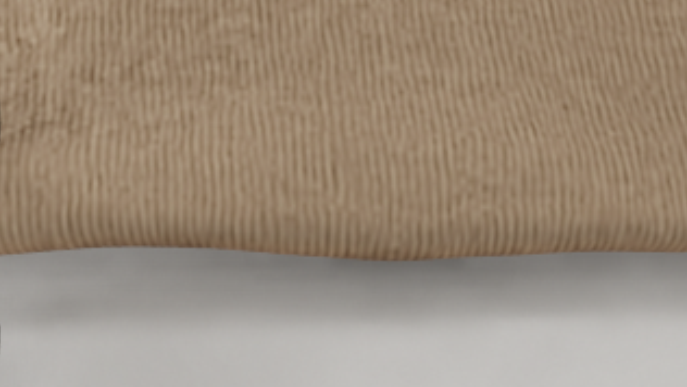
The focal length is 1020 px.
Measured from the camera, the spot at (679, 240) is 21 centimeters away.
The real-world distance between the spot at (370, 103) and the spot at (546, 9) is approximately 5 centimeters.
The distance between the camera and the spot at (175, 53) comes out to 22 centimeters.
